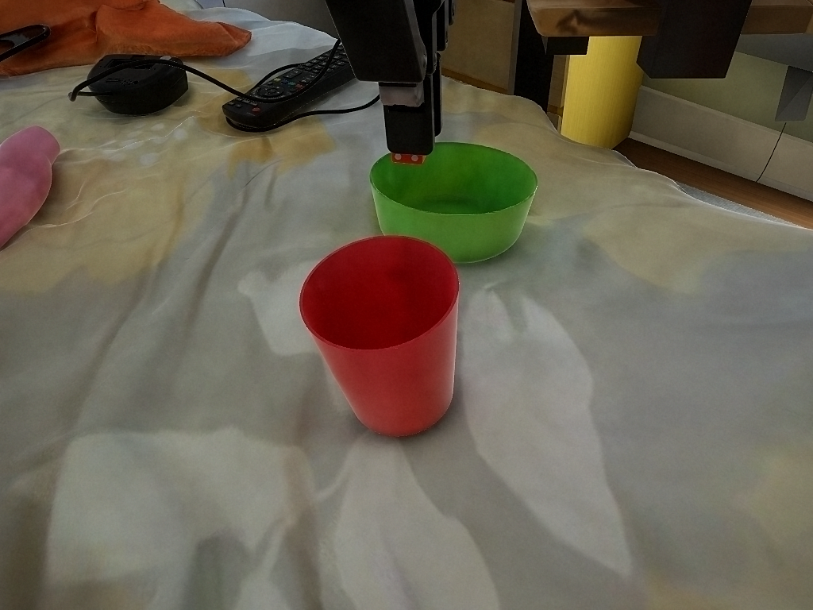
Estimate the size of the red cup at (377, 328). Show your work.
Real span ≈ 10.1 cm
Edges: (372, 430), (382, 236)
Span in pixels = √((382 − 372)² + (430 − 236)²) = 194 px
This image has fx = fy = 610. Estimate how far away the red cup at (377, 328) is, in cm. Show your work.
Depth = focal length × real span / span in pixels = 610 × 10.1 / 194 = 31.8 cm
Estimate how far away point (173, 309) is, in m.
0.41
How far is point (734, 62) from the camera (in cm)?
163.0
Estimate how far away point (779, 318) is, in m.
0.36
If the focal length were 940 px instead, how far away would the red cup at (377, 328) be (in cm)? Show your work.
Depth = focal length × real span / span in pixels = 940 × 10.1 / 194 = 48.9 cm
